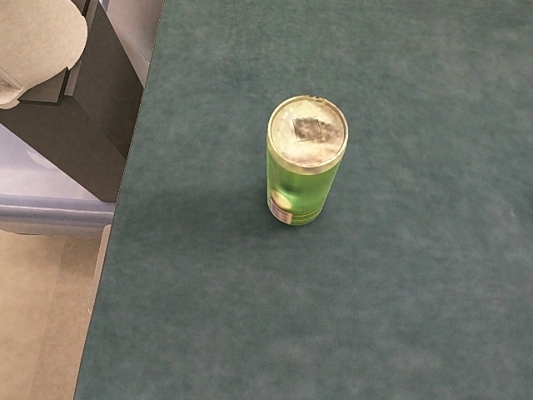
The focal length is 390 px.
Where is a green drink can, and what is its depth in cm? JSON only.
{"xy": [313, 132], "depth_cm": 27.7}
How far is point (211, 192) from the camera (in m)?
0.413
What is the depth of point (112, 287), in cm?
38.3
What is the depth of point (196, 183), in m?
0.416
